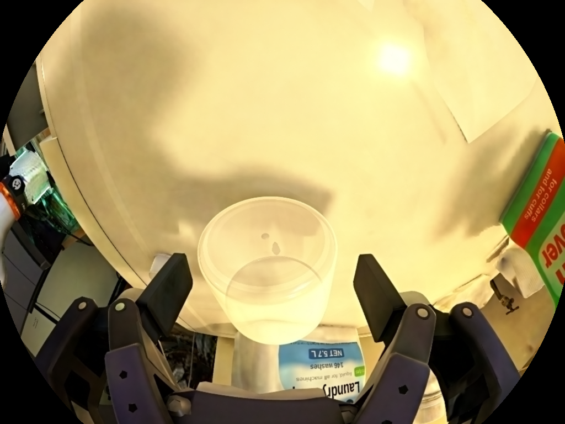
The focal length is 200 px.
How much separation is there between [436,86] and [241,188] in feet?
0.370

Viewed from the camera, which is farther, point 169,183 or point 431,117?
point 169,183

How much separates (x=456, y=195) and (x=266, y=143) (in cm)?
13.2

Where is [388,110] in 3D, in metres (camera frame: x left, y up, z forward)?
(-0.047, 0.045, 0.073)

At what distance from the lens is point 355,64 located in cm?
6.1

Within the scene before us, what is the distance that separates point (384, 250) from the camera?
0.144 m

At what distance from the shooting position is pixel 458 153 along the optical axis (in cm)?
8.2

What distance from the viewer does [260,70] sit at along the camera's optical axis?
64mm

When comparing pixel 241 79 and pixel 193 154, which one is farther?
pixel 193 154

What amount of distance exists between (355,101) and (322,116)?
0.016 m

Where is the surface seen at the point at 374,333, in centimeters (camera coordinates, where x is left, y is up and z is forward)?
(-3.7, -4.9, 6.4)

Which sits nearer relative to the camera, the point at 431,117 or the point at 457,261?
the point at 431,117

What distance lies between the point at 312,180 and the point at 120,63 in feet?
0.377

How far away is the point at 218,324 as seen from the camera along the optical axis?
1.001 feet

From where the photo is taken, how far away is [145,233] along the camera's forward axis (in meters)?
0.134

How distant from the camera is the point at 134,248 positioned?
0.146 meters

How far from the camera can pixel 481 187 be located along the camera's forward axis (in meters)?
0.097
